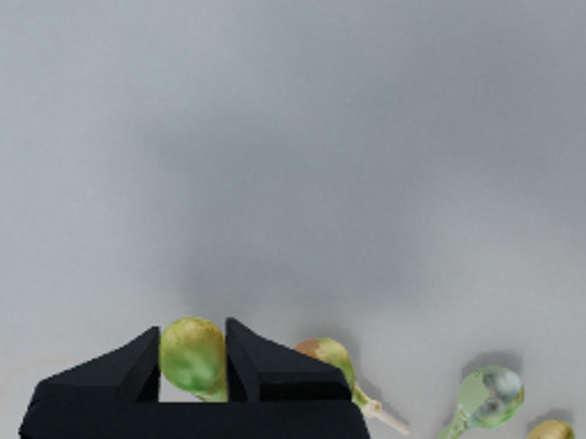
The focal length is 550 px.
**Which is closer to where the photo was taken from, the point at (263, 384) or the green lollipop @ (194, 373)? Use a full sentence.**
Comparing the point at (263, 384) with the green lollipop @ (194, 373), the nearer to the camera is the point at (263, 384).

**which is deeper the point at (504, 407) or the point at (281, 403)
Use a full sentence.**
Measured from the camera, the farther of the point at (504, 407) and the point at (281, 403) is the point at (504, 407).

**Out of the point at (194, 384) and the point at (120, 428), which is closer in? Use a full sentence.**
Out of the point at (194, 384) and the point at (120, 428), closest to the camera is the point at (120, 428).

